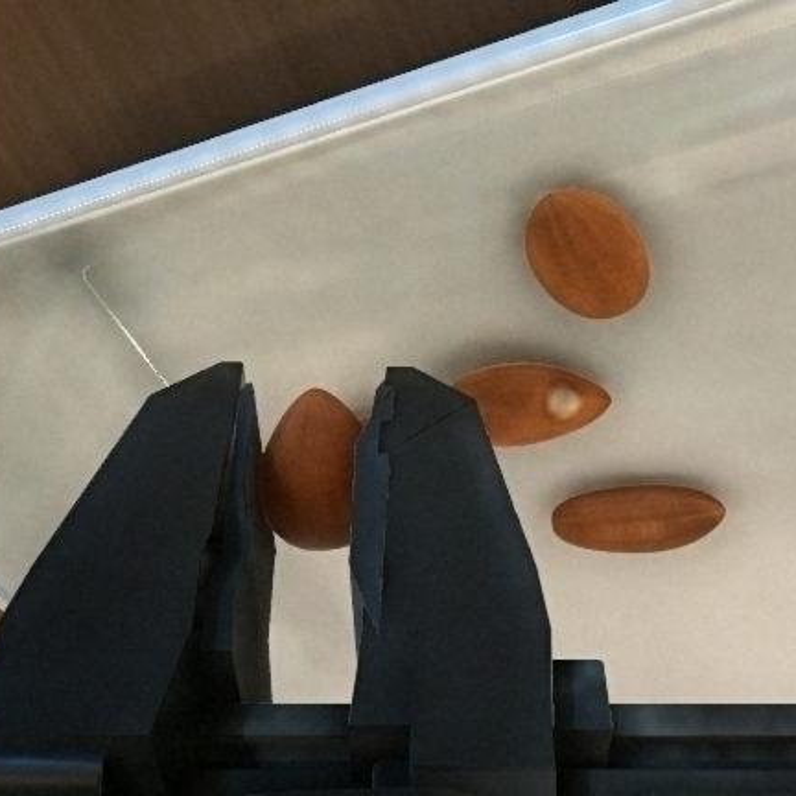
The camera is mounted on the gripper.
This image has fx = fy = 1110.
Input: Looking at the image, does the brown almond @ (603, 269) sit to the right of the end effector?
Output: Yes
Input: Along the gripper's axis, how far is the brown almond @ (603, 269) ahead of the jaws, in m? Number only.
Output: 0.018
